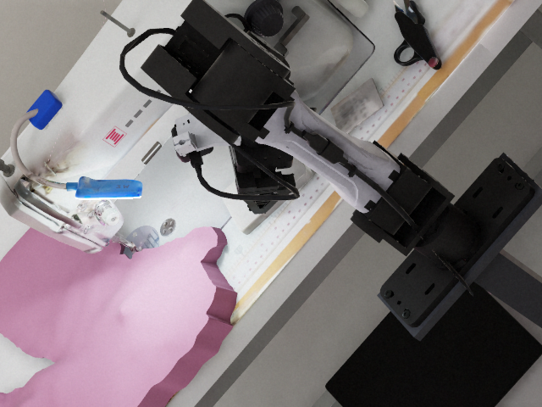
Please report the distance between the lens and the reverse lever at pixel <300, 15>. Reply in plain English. The depth is 2.42 m.
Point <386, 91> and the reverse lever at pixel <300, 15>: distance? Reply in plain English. The distance is about 0.13 m.
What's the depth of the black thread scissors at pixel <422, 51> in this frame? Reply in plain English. Estimated at 2.41 m.
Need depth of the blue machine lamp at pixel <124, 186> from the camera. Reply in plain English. 2.38 m from the camera.
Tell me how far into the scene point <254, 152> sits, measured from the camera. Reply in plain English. That's 2.38 m.
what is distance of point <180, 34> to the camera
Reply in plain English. 2.06 m or so.
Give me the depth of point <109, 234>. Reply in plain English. About 2.52 m from the camera.
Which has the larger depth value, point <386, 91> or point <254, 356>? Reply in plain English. Point <254, 356>.
